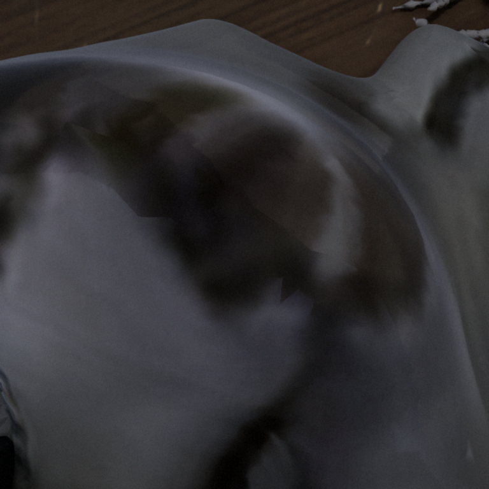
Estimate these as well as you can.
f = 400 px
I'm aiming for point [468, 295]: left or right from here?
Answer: right
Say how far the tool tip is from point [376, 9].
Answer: 18.0 cm
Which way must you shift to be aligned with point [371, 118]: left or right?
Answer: right
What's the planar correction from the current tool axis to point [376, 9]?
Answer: right: 6.1 cm; up: 11.2 cm
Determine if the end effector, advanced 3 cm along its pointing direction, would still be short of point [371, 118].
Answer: yes
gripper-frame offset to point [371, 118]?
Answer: right: 3.9 cm; up: 7.2 cm; forward: 4.0 cm
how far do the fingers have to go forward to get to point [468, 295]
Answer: 0.8 cm
